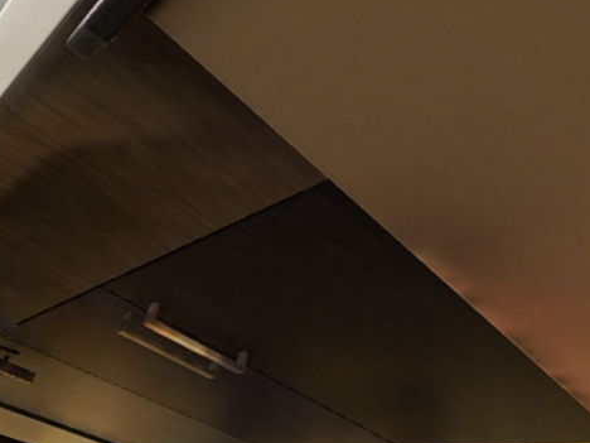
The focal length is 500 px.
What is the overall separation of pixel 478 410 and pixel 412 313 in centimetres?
25.1

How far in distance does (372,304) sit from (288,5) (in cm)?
32.3

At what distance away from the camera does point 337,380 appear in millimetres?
623

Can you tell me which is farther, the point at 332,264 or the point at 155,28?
the point at 332,264

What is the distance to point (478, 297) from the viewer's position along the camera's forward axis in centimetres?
31.9

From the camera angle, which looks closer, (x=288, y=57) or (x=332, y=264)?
(x=288, y=57)

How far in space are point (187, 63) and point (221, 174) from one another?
9.1 centimetres

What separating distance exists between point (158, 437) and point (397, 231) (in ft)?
3.227

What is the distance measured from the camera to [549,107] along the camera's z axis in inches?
7.74

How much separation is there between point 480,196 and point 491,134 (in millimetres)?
41

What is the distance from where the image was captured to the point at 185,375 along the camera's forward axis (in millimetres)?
712

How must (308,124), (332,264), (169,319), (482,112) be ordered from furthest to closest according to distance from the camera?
(169,319), (332,264), (308,124), (482,112)

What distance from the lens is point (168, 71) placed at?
27.7cm

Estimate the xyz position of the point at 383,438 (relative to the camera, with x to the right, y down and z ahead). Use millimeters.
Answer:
(137, 334, 793)

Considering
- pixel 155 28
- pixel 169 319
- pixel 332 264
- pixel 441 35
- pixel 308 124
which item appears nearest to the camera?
pixel 441 35

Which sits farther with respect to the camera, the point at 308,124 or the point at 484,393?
the point at 484,393

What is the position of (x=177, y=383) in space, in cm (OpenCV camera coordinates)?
(-17.4, 23.6, 74.8)

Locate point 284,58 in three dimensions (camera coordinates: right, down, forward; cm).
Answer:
(-0.4, -6.6, 19.9)

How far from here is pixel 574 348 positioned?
0.352 meters

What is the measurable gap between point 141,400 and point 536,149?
2.683ft

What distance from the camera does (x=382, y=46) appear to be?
18.7 centimetres

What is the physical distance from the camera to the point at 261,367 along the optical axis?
63.5cm

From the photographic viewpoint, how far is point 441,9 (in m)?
0.171
